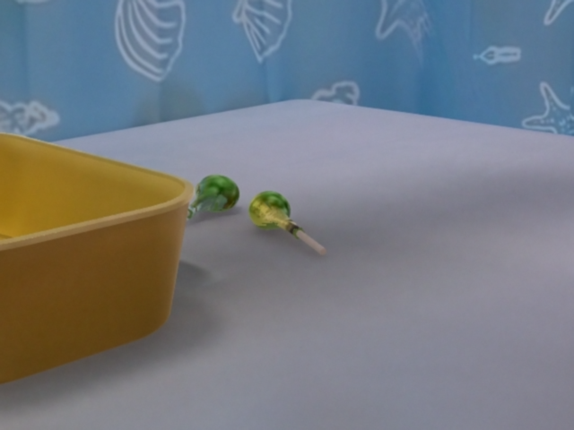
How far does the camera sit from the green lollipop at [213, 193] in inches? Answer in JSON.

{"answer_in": 28.3}

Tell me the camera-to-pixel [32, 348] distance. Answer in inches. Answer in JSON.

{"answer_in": 17.9}

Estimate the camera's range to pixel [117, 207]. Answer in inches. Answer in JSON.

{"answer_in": 22.4}

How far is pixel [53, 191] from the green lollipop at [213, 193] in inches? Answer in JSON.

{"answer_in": 5.3}

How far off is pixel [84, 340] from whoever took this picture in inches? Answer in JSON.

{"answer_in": 18.7}

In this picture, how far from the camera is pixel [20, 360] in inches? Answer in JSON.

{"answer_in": 17.9}

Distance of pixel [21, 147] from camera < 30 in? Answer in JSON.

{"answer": true}

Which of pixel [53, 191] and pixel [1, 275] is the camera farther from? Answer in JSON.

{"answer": "pixel [53, 191]"}

